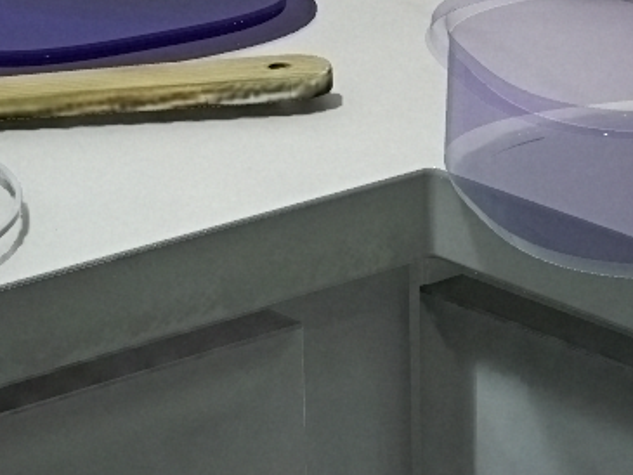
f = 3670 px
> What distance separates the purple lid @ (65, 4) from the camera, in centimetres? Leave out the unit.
133.9
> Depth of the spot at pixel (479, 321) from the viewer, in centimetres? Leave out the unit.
118.3
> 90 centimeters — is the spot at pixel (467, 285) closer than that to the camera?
No.
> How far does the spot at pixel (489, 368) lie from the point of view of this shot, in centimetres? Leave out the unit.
118.4
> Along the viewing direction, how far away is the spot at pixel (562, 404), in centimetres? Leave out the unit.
116.0
